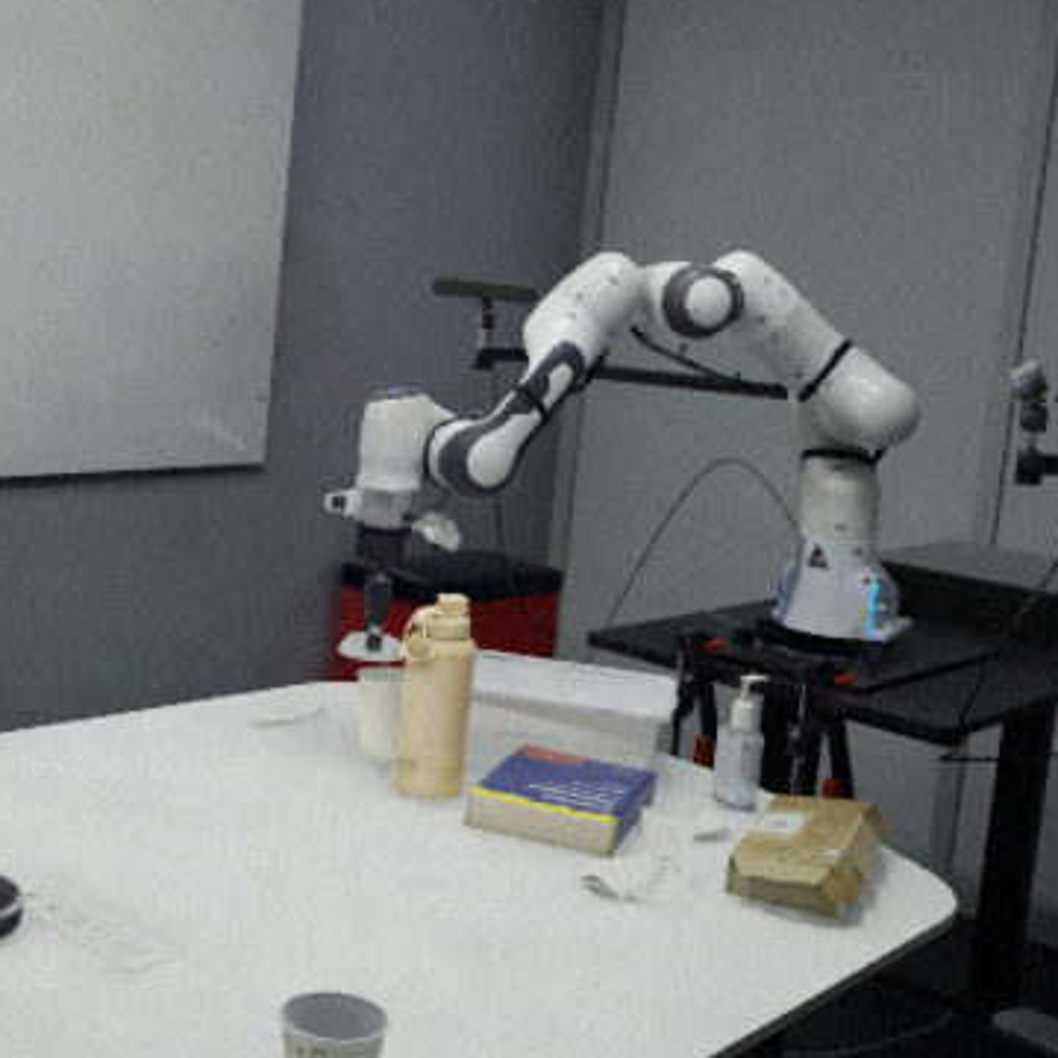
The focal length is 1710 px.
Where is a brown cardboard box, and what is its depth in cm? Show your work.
Pixel: (792, 868)
Endpoints: (745, 834), (872, 866)
Apparent size = √((872 - 745)² + (866 - 834)²) = 131 px
Real size ≈ 14.7 cm
Distance = focal length × real size / apparent size = 1710 × 14.7 / 131 = 191.9 cm
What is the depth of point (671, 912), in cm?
191.5
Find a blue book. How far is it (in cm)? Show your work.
Pixel: (580, 803)
Endpoints: (479, 782), (639, 817)
Apparent size = √((639 - 479)² + (817 - 782)²) = 164 px
Real size ≈ 20.9 cm
Distance = focal length × real size / apparent size = 1710 × 20.9 / 164 = 217.9 cm
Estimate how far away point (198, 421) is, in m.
3.790
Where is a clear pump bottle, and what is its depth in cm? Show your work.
Pixel: (736, 742)
Endpoints: (732, 807), (747, 676)
Apparent size = √((747 - 732)² + (807 - 676)²) = 132 px
Real size ≈ 17.6 cm
Distance = focal length × real size / apparent size = 1710 × 17.6 / 132 = 228.0 cm
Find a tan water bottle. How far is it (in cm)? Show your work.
Pixel: (427, 745)
Endpoints: (426, 799), (441, 637)
Apparent size = √((441 - 426)² + (799 - 637)²) = 163 px
Real size ≈ 21.1 cm
Distance = focal length × real size / apparent size = 1710 × 21.1 / 163 = 221.4 cm
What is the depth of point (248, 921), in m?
1.789
